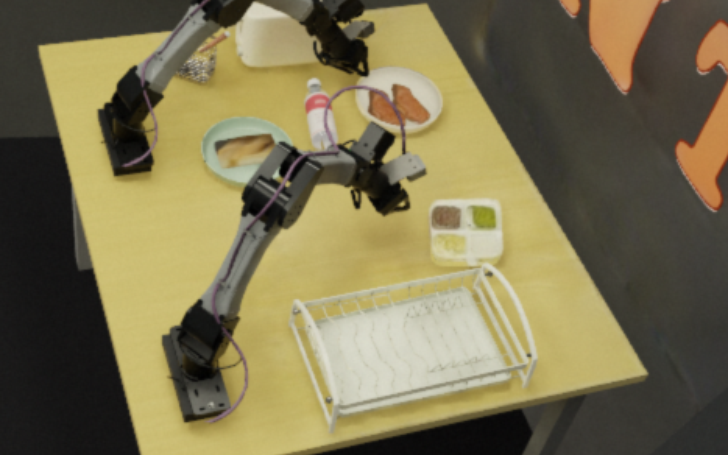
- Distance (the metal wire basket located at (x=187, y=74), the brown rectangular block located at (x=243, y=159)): 1 ft
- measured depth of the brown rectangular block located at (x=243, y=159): 8 ft
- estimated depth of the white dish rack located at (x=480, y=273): 8 ft
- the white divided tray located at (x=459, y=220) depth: 8 ft
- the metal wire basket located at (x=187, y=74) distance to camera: 9 ft
